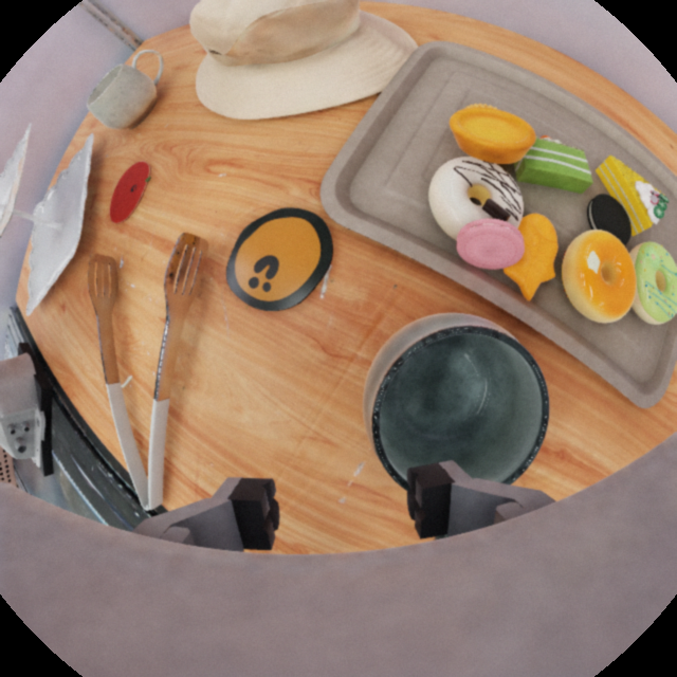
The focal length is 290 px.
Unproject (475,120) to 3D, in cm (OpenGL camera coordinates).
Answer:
(10.1, 16.0, -15.6)

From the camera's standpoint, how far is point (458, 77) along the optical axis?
0.185 meters

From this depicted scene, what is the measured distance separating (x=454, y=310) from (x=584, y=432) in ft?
0.496

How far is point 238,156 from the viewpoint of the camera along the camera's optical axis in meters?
0.235

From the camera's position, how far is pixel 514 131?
0.144 metres

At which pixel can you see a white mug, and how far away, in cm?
(123, 91), 20.9 cm

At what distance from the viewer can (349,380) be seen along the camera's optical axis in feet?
0.686

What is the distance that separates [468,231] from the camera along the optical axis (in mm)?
156

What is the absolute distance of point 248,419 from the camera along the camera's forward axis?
22.7cm

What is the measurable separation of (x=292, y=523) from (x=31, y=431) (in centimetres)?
50.7

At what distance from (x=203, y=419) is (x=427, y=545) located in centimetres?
24.7

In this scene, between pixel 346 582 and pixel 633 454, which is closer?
pixel 346 582

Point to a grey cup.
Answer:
[489,397]

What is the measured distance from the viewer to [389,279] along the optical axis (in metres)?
0.203

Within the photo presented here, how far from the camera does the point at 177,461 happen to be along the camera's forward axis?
0.246m

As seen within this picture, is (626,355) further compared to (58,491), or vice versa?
(58,491)

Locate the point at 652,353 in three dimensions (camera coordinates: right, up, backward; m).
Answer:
(0.274, -0.013, -0.149)

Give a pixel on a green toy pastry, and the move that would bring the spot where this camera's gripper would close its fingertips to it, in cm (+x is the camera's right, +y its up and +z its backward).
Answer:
(551,167), offset (15.9, 17.8, -6.7)

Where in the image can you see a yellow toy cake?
[630, 182]

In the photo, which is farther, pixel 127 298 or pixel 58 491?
pixel 58 491

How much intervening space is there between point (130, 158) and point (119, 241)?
13.4cm
